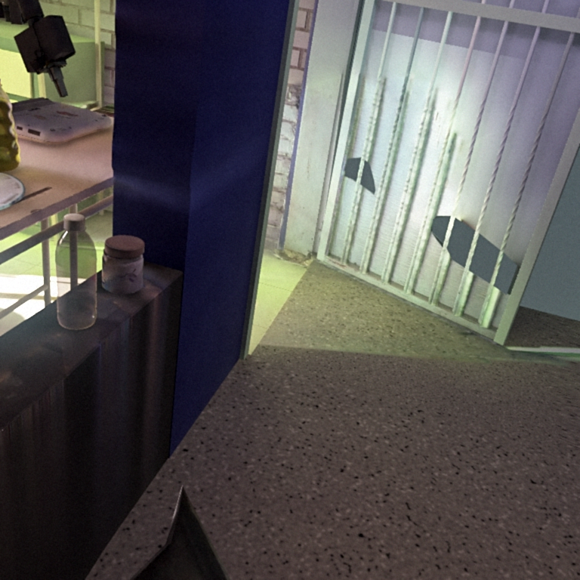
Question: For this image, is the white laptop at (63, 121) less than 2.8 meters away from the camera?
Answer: Yep

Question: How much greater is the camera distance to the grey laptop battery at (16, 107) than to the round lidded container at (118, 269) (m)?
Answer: Depth-wise, the grey laptop battery at (16, 107) exceeds the round lidded container at (118, 269) by 0.31 meters.

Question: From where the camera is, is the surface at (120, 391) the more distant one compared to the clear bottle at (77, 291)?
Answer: Yep

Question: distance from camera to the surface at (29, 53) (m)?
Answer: The range from the camera to the surface at (29, 53) is 1.37 meters.

